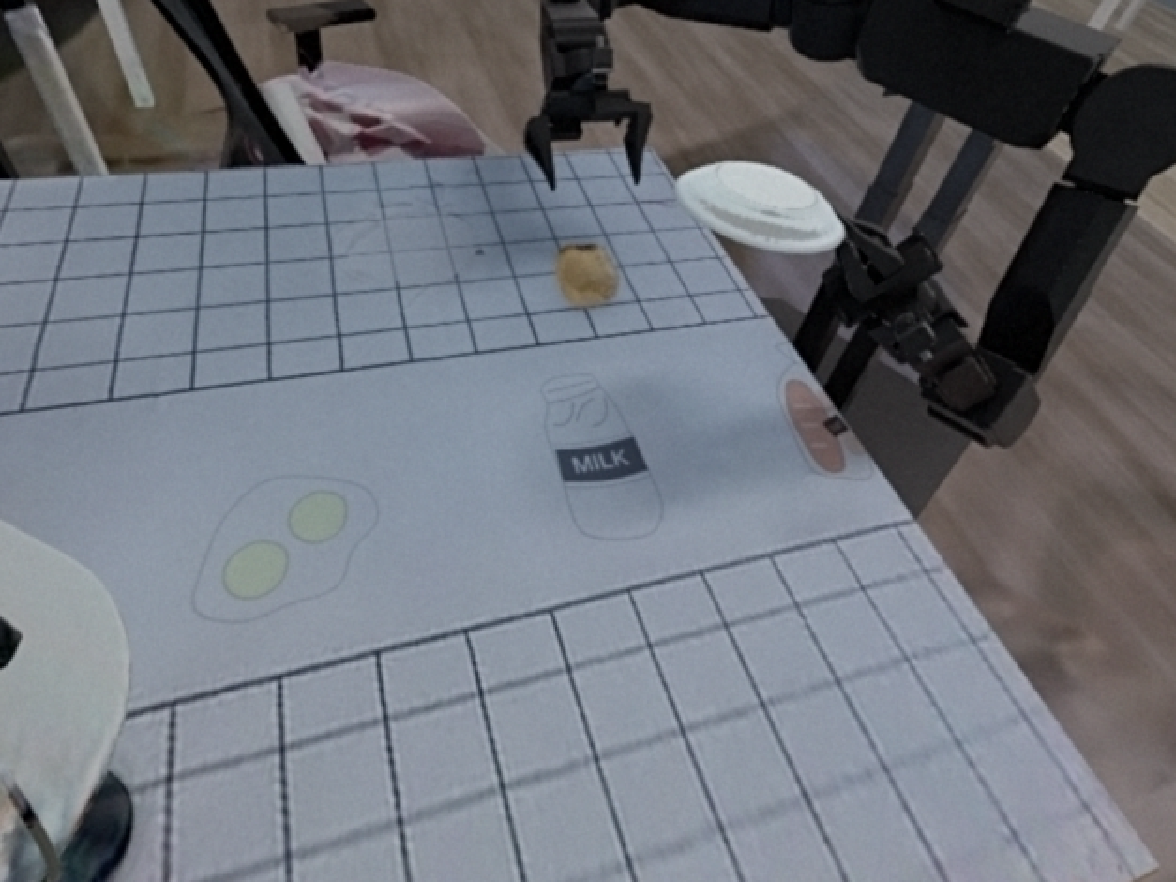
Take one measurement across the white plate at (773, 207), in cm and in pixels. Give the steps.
Real size ≈ 15.0 cm
Opposite edges: (675, 184), (841, 226)
Apparent size = √((841 - 675)² + (226 - 184)²) = 171 px
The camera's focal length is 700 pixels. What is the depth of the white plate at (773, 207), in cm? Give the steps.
Distance = focal length · real size / apparent size = 700 · 15.0 / 171 = 61.4 cm
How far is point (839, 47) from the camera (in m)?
0.951
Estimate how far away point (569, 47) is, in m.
0.821
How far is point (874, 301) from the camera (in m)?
0.669
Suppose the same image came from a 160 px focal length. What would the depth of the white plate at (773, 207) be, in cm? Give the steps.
Distance = focal length · real size / apparent size = 160 · 15.0 / 171 = 14.0 cm
